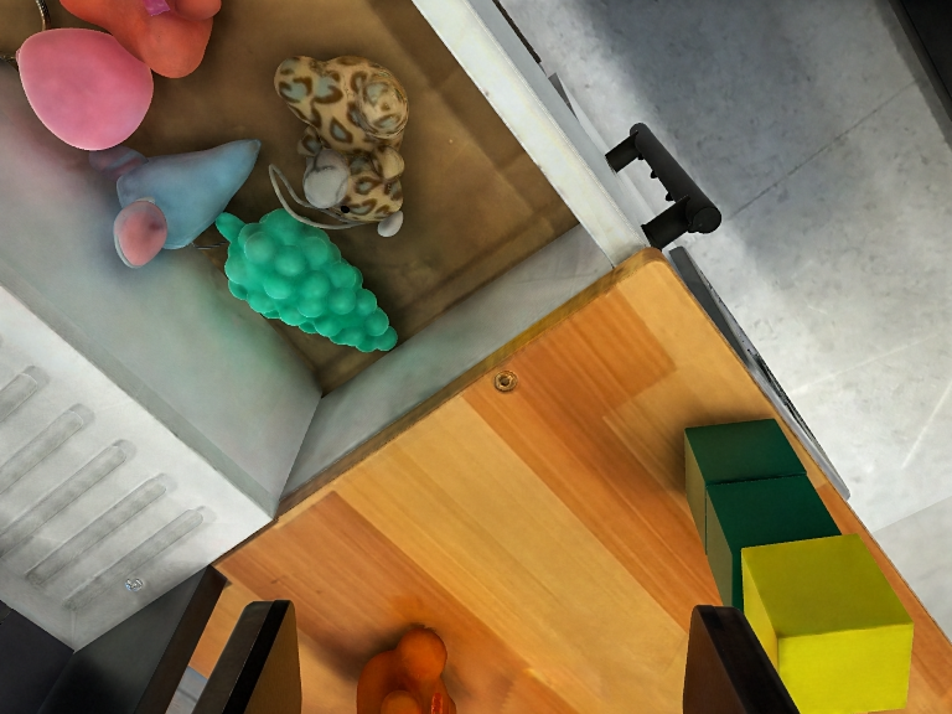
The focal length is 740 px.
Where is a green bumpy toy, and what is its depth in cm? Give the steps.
Position in the image: (310, 284)
Endpoints: (219, 231), (395, 330)
Size in the image = sqrt((395 - 219)**2 + (330 - 231)**2) = 202 px
Actual size ~ 8.2 cm
Distance from the camera = focal length * actual size / size in the image = 740 * 8.2 / 202 = 30.0 cm
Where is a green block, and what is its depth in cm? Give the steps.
Position in the image: (744, 450)
Endpoints: (686, 496), (785, 437)
Size in the image = sqrt((785 - 686)**2 + (496 - 437)**2) = 115 px
Actual size ~ 3.8 cm
Distance from the camera = focal length * actual size / size in the image = 740 * 3.8 / 115 = 24.5 cm
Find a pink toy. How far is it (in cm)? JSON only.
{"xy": [117, 93], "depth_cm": 25.7}
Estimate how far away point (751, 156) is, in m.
0.763
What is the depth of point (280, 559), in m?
0.277
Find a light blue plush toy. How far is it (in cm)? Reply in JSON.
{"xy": [186, 202], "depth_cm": 29.0}
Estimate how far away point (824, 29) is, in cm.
70.5
